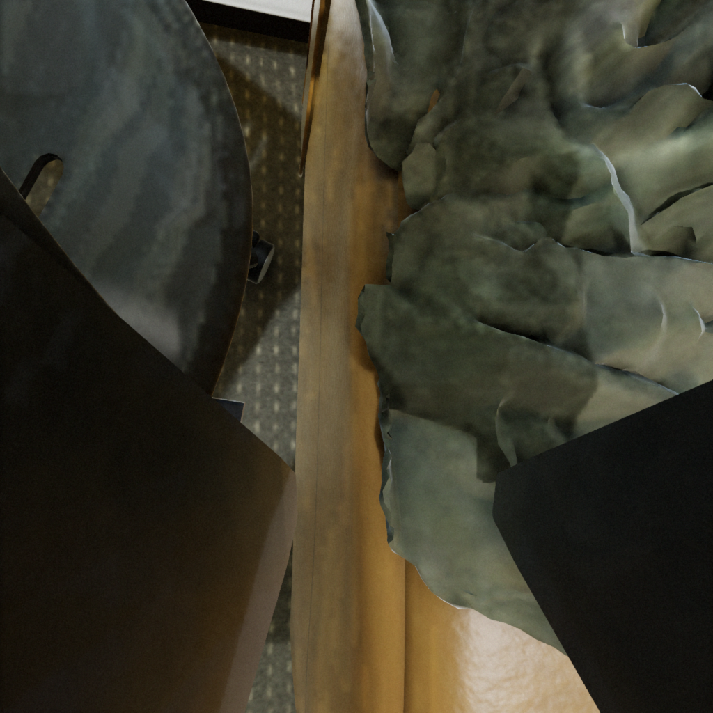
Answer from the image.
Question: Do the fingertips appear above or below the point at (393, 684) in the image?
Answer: Above.

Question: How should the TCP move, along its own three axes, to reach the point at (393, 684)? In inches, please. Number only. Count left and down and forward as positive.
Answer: -0.1, 3.2, 0.5

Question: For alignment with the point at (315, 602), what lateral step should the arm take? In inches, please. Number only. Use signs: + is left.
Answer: 1.3

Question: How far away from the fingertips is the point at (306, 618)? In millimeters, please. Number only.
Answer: 233

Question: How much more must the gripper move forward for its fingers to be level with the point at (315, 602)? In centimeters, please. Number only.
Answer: 10.4

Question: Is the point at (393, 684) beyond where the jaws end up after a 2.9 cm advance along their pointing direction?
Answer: Nope.

